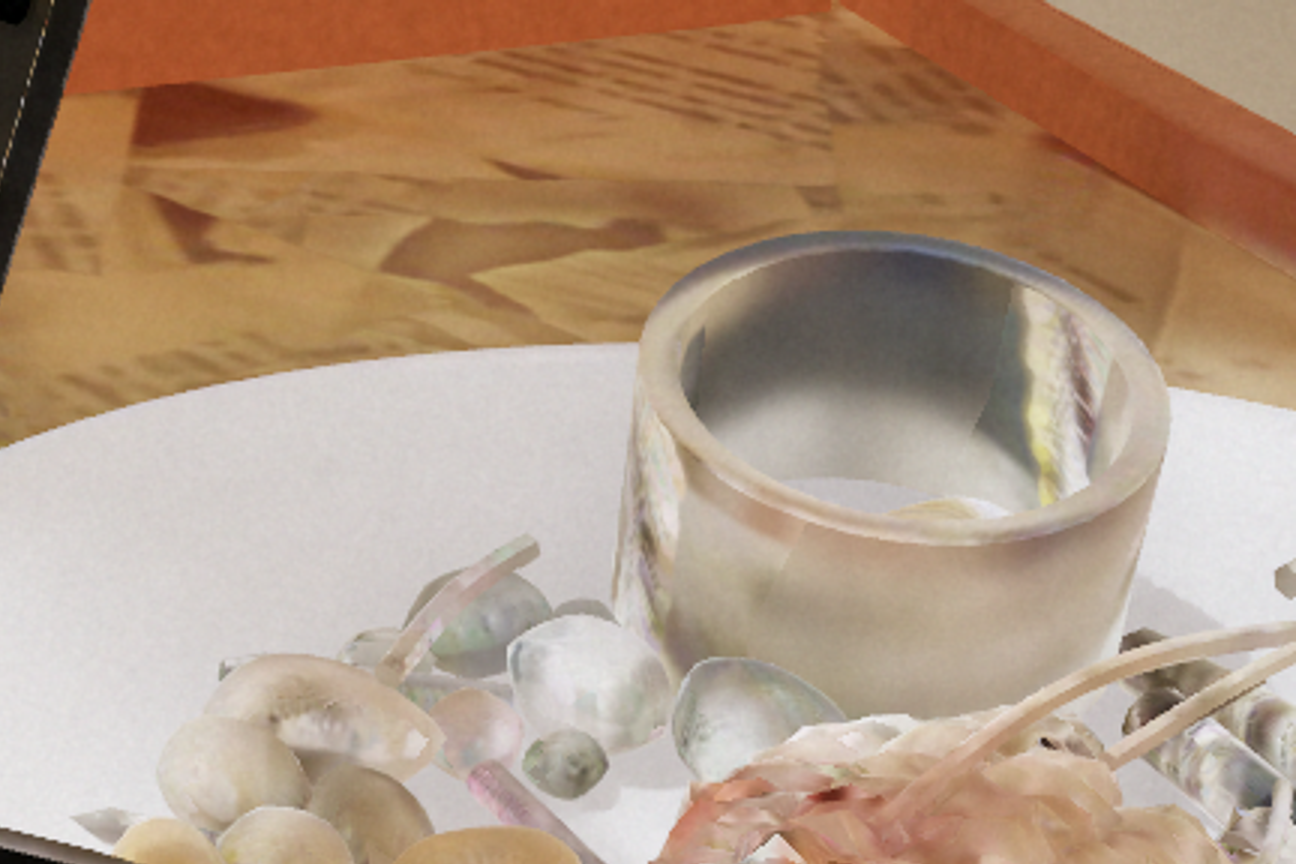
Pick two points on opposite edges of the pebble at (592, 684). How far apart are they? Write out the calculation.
Actual size ~ 1.1 cm
Edge pixels: (522, 708), (659, 663)
Apparent size = sqrt((659 - 522)**2 + (708 - 663)**2) = 144 px
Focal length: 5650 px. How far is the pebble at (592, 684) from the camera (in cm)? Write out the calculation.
Depth = focal length * actual size / apparent size = 5650 * 1.1 / 144 = 43.2 cm
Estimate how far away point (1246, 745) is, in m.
0.435
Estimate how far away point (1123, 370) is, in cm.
44.1
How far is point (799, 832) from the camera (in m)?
0.394
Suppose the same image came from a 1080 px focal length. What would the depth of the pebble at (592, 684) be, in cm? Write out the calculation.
Depth = focal length * actual size / apparent size = 1080 * 1.1 / 144 = 8.2 cm
